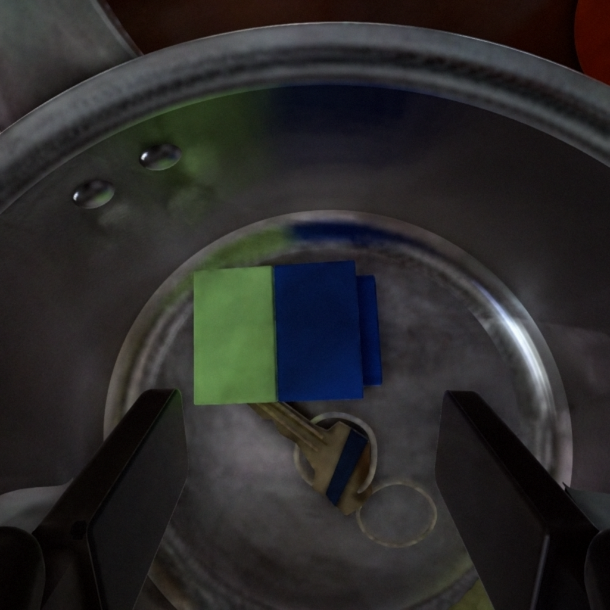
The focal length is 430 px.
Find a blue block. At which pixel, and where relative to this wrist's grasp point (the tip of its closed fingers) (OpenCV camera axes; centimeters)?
(330,356), offset (0.4, -1.3, 0.6)

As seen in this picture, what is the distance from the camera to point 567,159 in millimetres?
61

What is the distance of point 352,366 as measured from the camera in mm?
96

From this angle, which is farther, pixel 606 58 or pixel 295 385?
pixel 606 58

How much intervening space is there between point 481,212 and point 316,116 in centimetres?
4.3

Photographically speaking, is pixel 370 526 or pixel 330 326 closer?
pixel 330 326

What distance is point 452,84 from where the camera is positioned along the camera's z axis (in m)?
0.057

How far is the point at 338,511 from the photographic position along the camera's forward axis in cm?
13.2

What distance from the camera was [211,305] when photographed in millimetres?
102

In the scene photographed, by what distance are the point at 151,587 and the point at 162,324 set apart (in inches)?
3.03

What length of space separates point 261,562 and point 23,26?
0.143m

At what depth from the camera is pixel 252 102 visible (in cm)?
6.5

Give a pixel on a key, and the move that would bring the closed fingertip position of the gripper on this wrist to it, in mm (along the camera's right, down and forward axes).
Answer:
[337, 467], offset (8, 24, 36)

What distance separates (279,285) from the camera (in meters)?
0.101

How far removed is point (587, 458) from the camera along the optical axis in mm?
111

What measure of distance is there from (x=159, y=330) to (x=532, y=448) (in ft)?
0.384

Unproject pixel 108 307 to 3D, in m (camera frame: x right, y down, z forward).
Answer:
(-0.051, 0.001, 0.112)

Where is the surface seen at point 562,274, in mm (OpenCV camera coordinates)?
(54, -6, 91)
